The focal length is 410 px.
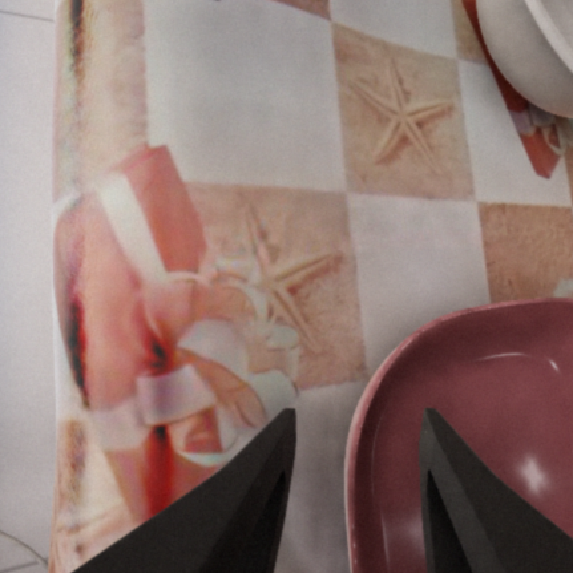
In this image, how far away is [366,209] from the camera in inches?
5.94

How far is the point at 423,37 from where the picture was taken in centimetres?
17.1

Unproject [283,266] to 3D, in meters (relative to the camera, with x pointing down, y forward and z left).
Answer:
(-0.006, 0.137, -0.003)

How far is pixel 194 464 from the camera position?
0.123 metres

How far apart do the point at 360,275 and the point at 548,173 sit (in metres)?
0.120

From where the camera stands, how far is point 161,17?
136 millimetres

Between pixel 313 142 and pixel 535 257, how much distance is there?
11.5 centimetres

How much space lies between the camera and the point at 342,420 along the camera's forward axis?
0.138 meters

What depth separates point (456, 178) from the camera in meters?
0.167

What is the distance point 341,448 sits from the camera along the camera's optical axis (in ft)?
0.449

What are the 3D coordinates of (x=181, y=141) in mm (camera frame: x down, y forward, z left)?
(-44, 133, 28)

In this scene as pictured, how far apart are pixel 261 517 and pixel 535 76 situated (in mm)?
185

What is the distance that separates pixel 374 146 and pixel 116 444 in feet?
0.428

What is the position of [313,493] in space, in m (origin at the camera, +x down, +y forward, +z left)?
(0.065, 0.132, -0.012)

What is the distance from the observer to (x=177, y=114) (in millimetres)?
134

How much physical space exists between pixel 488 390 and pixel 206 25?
16.3cm

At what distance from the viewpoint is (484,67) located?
17.9 centimetres

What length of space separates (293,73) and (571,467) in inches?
7.65
